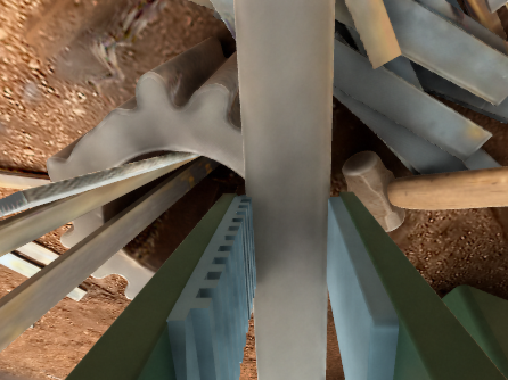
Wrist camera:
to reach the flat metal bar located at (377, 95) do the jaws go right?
Yes
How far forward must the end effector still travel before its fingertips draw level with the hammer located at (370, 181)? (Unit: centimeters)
23 centimeters
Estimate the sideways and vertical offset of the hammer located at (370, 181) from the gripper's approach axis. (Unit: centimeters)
8 centimeters to the right, then 4 centimeters down
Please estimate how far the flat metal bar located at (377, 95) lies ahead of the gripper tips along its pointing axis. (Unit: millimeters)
204 millimeters
